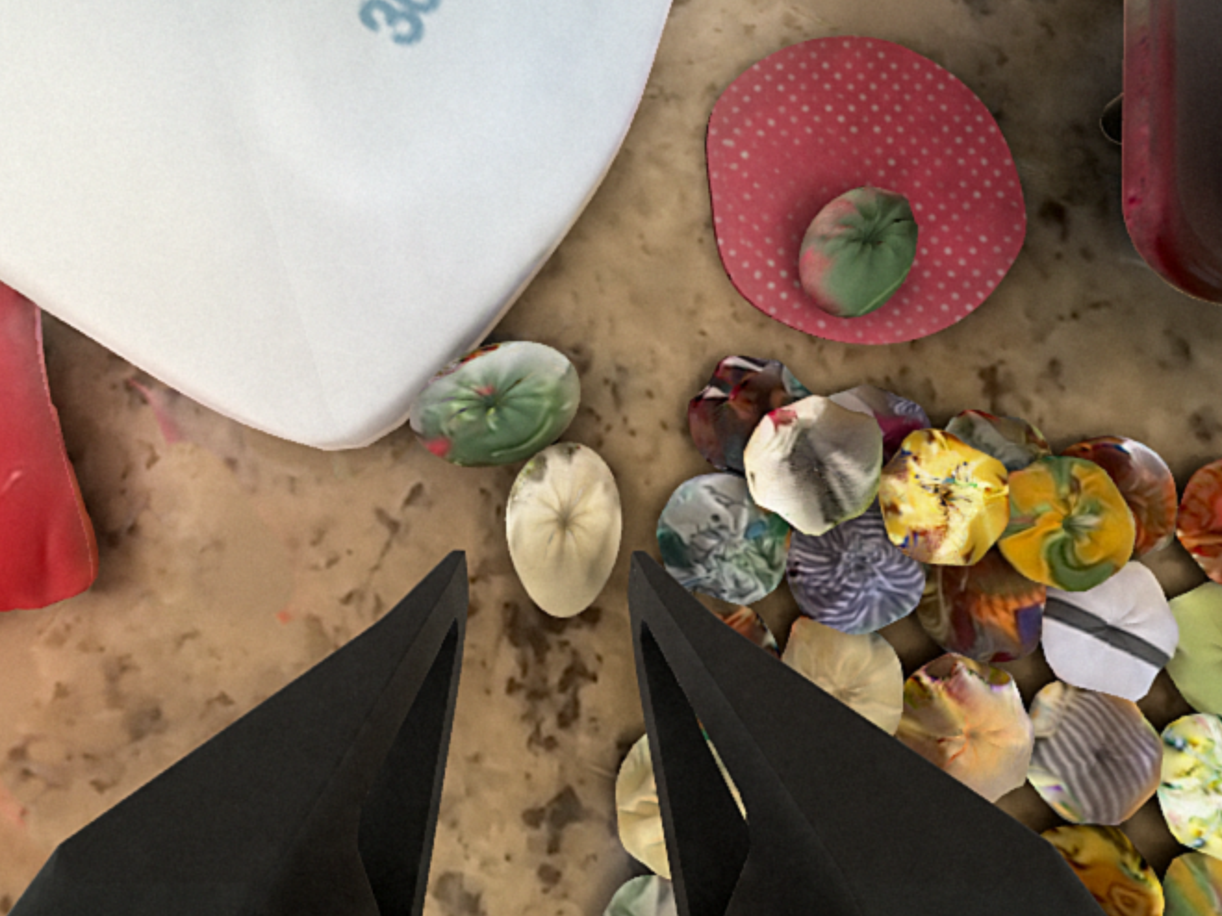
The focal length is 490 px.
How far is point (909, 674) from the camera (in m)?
0.14
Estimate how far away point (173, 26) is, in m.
0.10
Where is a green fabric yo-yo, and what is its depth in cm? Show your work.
Location: (876, 238)
Edge pixels: (806, 230), (908, 271)
Span in pixels = sqrt((908 - 806)^2 + (271 - 230)^2) = 110 px
Actual span: about 3.1 cm
Depth = focal length * actual span / span in pixels = 490 * 3.1 / 110 = 13.8 cm
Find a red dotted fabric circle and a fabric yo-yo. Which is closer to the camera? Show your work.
Red dotted fabric circle: pixel (809, 99), depth: about 15.5 cm
Fabric yo-yo: pixel (546, 492), depth: about 12.7 cm
Compare the depths: 12.7 < 15.5
Closer: fabric yo-yo
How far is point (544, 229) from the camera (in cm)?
13.2
